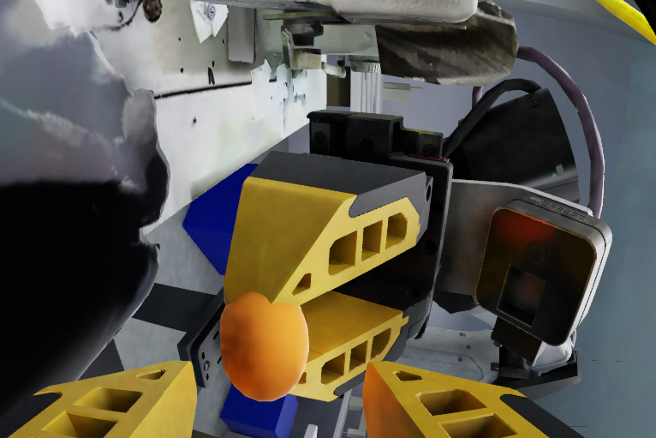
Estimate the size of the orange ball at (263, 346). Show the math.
Real span: about 2.3 cm
Endpoints: (220, 346), (309, 346)
Span in pixels = 309 - 220 = 89 px
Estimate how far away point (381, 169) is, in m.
0.120
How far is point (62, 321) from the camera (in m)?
0.203
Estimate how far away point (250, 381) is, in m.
0.091
